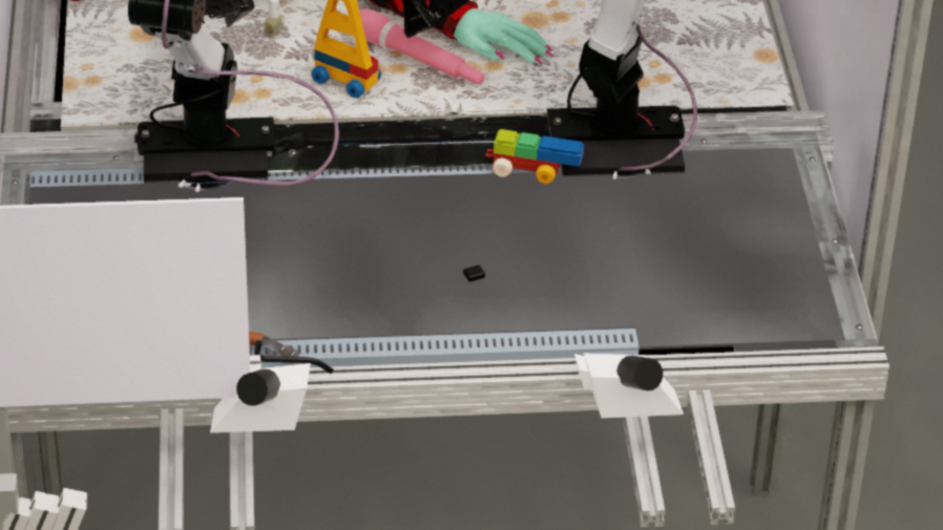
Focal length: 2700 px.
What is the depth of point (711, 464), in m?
3.512
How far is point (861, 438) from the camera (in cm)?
375.7
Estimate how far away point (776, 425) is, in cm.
444.0
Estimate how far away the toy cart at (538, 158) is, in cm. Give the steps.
Physical size ≈ 14.2 cm
Endpoints: (487, 150), (579, 165)
Size in the image = sqrt((579 - 487)^2 + (165 - 150)^2) = 93 px
Distance = focal length * physical size / size in the image = 2700 * 14.2 / 93 = 412.3 cm
